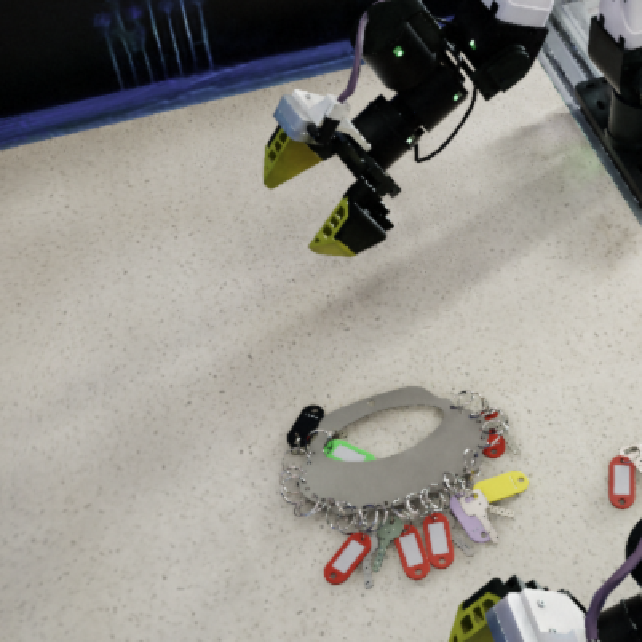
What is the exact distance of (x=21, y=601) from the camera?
3.141 feet

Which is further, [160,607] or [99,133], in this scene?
[99,133]

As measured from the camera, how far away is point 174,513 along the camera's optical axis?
3.263 ft

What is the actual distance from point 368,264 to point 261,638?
411mm

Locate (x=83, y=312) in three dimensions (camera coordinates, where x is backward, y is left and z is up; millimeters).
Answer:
(-1162, 236, 8)

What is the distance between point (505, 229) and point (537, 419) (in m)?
0.24

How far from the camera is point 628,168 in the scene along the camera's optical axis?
117.7cm

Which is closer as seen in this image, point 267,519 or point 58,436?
point 267,519

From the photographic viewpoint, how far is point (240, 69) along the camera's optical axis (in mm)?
1426

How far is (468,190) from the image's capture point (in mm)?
1213

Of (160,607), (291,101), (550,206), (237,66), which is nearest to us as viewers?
(160,607)

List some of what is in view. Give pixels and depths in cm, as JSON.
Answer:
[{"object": "metal key plate", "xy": [398, 481], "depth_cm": 97.9}, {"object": "red key tag", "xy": [618, 486], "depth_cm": 95.2}]

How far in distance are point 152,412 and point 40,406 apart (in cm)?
10.9

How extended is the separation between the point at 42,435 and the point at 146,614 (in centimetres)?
21.9

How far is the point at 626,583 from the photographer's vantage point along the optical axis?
898mm

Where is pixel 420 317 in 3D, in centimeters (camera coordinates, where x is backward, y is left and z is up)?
(-110.7, -9.8, 0.4)

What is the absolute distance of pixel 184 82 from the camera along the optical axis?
1.42m

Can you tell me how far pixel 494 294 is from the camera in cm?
111.4
